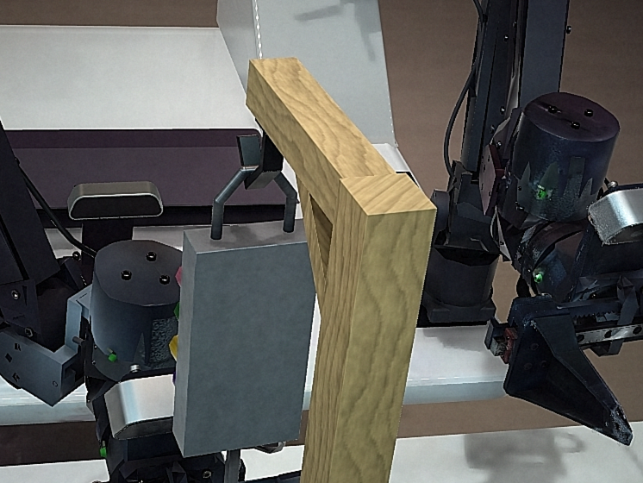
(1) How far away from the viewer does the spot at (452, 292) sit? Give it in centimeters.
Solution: 106.9
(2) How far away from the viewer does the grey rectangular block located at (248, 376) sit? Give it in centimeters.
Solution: 50.5
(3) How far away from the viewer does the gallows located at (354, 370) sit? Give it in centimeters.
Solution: 37.3
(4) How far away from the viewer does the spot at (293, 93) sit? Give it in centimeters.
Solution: 41.3
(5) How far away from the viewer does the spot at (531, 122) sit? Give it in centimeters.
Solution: 75.6
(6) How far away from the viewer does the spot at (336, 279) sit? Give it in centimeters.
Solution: 37.1
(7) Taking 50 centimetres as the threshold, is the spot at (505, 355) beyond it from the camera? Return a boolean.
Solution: true
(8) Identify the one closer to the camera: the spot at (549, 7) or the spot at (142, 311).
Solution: spot at (142, 311)
